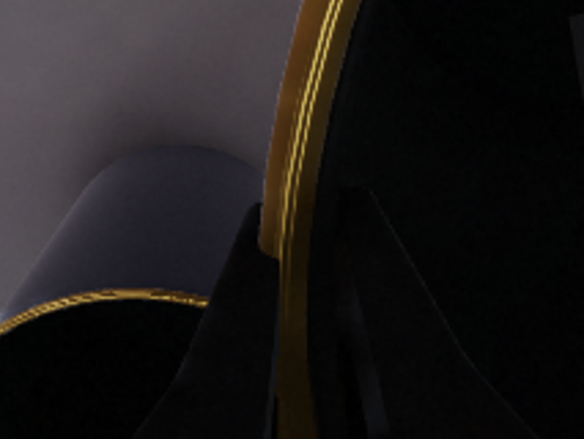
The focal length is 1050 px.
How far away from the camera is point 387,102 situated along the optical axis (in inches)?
10.50

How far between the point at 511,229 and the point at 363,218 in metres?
0.200

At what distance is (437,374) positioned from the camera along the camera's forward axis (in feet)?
0.272

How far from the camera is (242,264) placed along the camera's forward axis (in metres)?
0.103

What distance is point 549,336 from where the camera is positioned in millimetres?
262

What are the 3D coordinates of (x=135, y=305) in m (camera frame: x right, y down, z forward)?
(-0.124, 0.068, 0.838)

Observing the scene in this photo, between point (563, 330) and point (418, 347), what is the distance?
0.191 m

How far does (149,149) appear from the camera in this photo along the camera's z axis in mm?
765

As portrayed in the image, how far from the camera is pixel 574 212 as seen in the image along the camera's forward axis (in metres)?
0.327

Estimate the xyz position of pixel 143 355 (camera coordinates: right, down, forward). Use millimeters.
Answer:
(-116, 106, 832)

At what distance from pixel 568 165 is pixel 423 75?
0.194 ft

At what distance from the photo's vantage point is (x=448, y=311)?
8.97 inches

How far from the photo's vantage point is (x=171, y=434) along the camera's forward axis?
0.080 m

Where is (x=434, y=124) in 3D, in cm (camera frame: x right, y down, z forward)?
(4.3, -2.8, 31.4)

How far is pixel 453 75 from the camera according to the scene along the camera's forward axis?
0.372 metres
